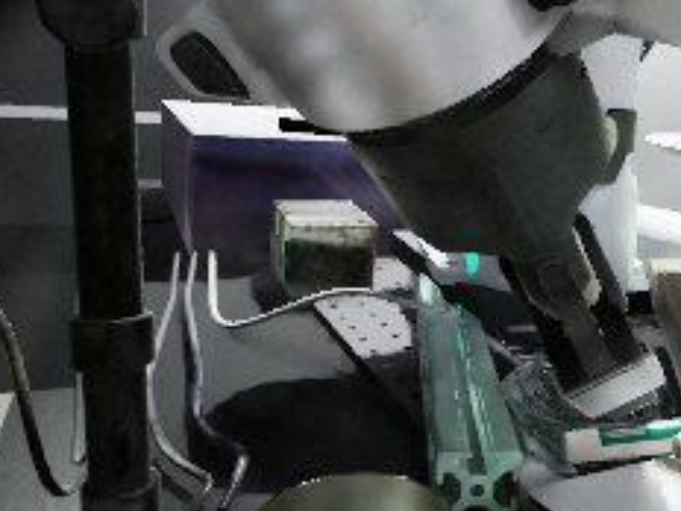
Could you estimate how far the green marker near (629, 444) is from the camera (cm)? 36.5 cm
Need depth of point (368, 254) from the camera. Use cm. 67.4 cm
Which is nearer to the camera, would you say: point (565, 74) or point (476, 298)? point (565, 74)
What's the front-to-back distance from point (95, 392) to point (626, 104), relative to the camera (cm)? 18.1 cm
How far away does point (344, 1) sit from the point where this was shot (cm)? 16.7 cm
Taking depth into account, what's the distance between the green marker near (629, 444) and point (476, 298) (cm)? 17.5 cm
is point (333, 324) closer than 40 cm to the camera no
